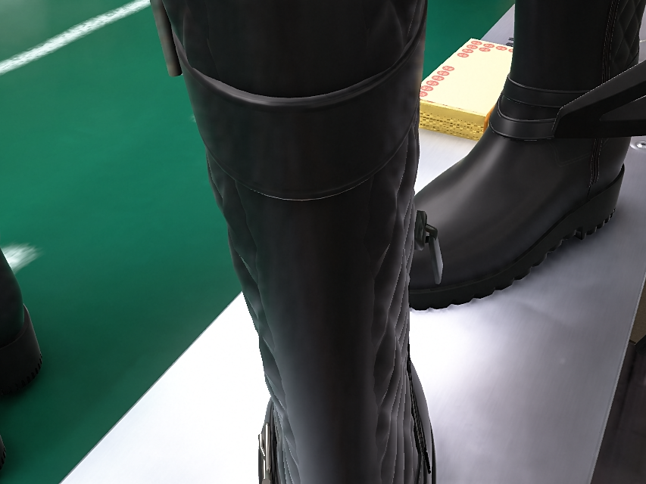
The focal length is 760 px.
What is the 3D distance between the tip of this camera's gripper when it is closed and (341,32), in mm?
54

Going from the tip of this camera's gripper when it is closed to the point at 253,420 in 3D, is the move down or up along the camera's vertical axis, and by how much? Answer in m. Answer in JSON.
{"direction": "down", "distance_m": 0.090}

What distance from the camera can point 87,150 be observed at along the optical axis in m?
0.732

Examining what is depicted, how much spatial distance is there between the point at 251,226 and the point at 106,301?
1.439 feet

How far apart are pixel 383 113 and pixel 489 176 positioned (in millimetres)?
391

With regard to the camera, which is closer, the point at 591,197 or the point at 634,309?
the point at 634,309

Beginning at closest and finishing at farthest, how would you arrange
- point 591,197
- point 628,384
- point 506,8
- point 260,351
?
point 260,351 → point 591,197 → point 506,8 → point 628,384

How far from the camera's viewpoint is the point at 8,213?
64.2 centimetres

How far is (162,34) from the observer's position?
161mm

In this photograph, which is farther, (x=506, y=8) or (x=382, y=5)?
(x=506, y=8)

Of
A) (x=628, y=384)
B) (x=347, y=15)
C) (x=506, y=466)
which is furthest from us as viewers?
(x=628, y=384)

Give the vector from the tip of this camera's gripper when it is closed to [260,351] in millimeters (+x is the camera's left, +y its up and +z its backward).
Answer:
(12, -15, -98)

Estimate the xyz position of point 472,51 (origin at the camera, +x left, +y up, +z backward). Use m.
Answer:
(-0.156, 0.199, -0.794)

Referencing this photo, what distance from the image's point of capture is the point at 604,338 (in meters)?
0.473

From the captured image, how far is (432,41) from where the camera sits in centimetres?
95.8

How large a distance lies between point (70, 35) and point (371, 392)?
0.936m

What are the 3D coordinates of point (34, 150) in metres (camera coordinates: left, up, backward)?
(0.274, 0.087, -0.732)

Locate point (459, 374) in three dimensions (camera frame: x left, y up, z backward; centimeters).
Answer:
(-8.0, -7.8, -44.9)

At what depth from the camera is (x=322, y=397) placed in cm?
15.5

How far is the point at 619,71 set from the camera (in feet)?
1.677

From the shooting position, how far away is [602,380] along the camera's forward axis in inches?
17.48

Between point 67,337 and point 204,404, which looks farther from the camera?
point 67,337

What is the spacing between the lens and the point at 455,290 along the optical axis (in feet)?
1.611

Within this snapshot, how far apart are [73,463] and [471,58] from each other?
0.550 m

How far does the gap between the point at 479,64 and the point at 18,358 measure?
0.517 meters

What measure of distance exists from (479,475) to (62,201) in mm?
431

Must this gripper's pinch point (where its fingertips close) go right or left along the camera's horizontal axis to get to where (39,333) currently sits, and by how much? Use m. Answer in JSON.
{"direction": "left", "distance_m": 0.189}
